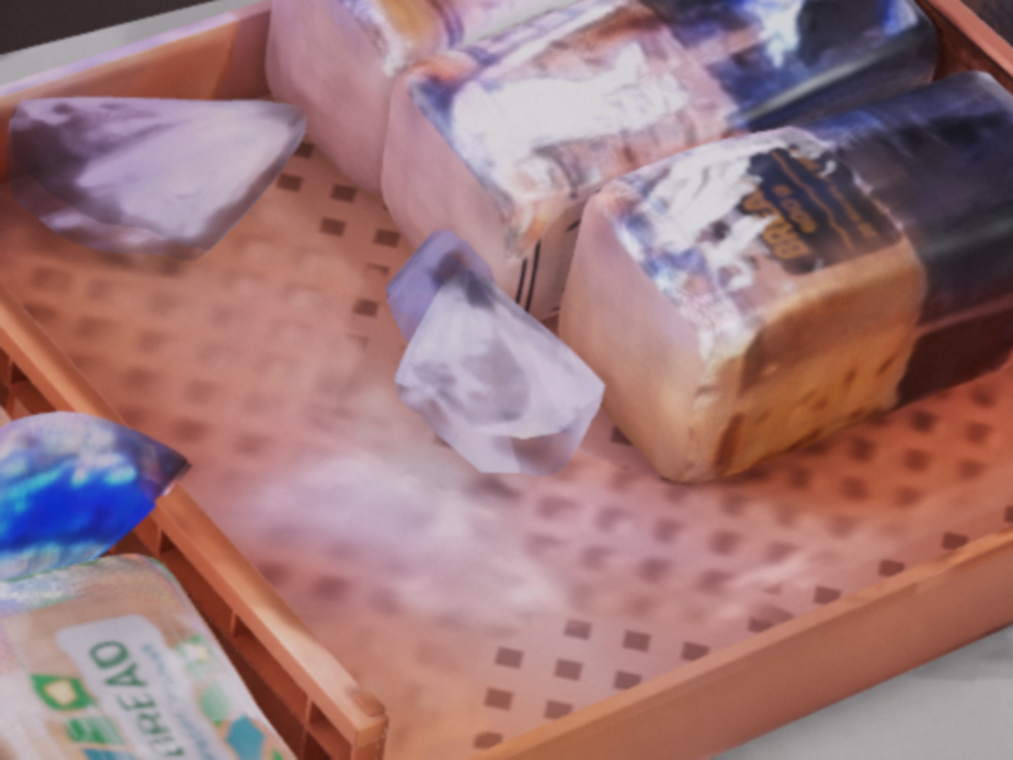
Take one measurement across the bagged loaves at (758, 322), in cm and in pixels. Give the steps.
Actual size ≈ 15.0 cm
Edges: (691, 148), (806, 444)
Size in the image = √((806 - 691)² + (444 - 148)²) = 318 px
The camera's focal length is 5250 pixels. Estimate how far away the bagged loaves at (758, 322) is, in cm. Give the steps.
Distance = focal length × actual size / size in the image = 5250 × 15.0 / 318 = 247.6 cm
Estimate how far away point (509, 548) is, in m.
2.396
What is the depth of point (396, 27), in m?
2.505
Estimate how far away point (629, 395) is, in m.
2.435
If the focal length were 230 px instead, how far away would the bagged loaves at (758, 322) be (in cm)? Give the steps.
Distance = focal length × actual size / size in the image = 230 × 15.0 / 318 = 10.8 cm
